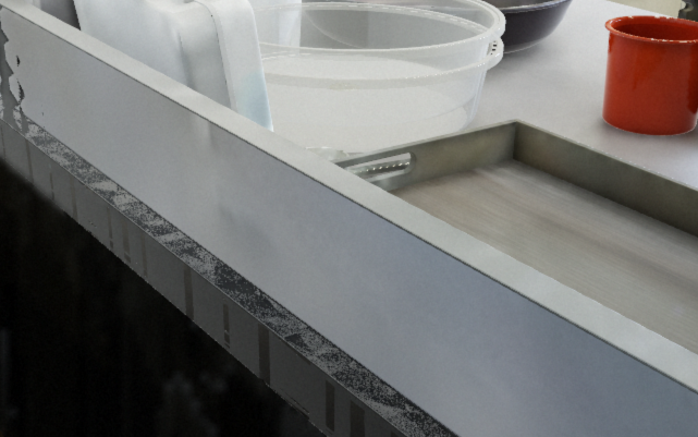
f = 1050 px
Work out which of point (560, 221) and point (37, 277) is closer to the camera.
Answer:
point (560, 221)
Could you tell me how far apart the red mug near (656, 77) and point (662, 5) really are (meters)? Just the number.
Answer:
1.851
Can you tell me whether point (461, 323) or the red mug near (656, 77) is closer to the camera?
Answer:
point (461, 323)
